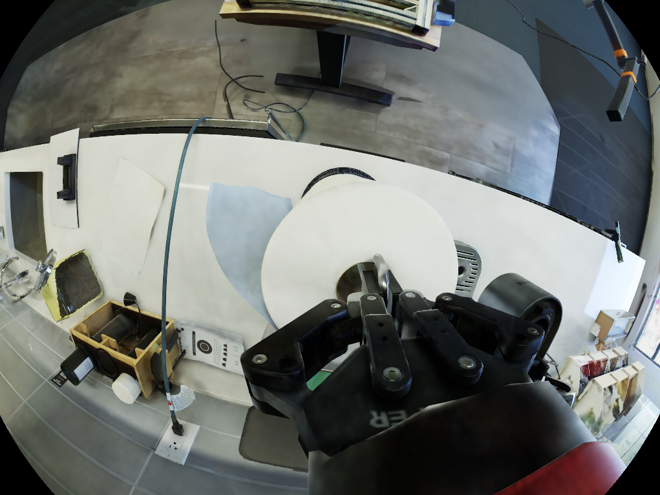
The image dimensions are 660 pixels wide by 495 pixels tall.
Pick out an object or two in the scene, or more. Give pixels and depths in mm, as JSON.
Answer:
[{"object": "cord", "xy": [166, 260], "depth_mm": 416}, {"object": "white paper sheet", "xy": [136, 193], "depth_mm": 484}, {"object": "wall outlet", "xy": [180, 449], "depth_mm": 345}]

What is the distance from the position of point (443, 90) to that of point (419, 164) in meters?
0.495

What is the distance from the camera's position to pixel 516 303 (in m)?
0.267

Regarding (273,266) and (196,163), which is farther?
(196,163)

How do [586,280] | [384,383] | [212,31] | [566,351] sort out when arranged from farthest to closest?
[212,31], [566,351], [586,280], [384,383]

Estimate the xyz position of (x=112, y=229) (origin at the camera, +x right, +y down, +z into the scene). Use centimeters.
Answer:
(-57.8, -4.9, 50.5)

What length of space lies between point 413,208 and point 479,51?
1.791 meters

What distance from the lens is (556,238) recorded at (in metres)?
0.528

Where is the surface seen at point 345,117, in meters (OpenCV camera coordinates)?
(0.083, -0.689, 1.236)

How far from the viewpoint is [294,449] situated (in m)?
0.325

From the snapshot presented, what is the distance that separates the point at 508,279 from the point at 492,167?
1.346 meters

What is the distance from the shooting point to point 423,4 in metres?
0.410

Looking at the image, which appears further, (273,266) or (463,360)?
(273,266)

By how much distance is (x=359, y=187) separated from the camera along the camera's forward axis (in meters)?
0.152

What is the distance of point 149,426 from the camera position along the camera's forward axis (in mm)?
369

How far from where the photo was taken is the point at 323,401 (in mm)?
66

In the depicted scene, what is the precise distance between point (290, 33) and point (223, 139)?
1179mm

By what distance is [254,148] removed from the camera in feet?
1.542
